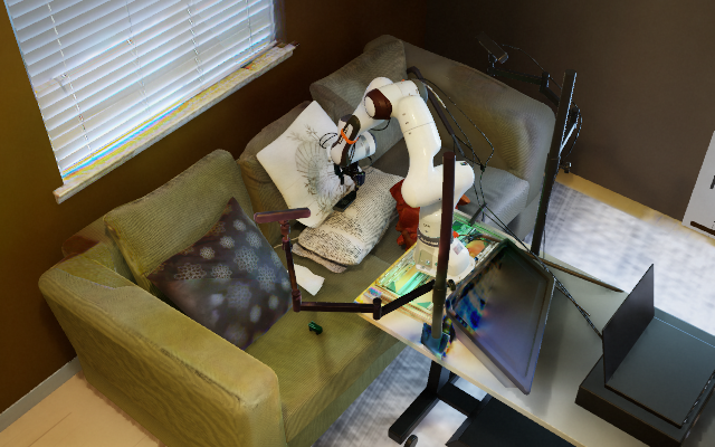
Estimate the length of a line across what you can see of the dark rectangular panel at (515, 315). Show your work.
Actual size ≈ 36.3 cm
Edge pixels: (475, 356), (553, 278)
Size in pixels = √((553 - 475)² + (356 - 278)²) = 110 px
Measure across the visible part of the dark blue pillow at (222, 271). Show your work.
Actual size ≈ 43.2 cm
Edge pixels: (195, 242), (272, 324)
Size in pixels = √((272 - 195)² + (324 - 242)²) = 112 px
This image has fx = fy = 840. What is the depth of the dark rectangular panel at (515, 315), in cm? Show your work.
Distance from the camera = focal length · actual size / size in pixels = 840 · 36.3 / 110 = 277.2 cm
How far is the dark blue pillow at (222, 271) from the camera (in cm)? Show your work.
Distance from the camera = focal length · actual size / size in pixels = 840 · 43.2 / 112 = 324.0 cm
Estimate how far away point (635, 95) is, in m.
4.103
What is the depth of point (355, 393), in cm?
343.0
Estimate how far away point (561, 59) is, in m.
4.264
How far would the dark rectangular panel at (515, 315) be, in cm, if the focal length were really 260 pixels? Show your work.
Distance from the camera = focal length · actual size / size in pixels = 260 · 36.3 / 110 = 85.8 cm
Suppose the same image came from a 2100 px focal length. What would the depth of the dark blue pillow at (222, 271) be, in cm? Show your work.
Distance from the camera = focal length · actual size / size in pixels = 2100 · 43.2 / 112 = 810.0 cm
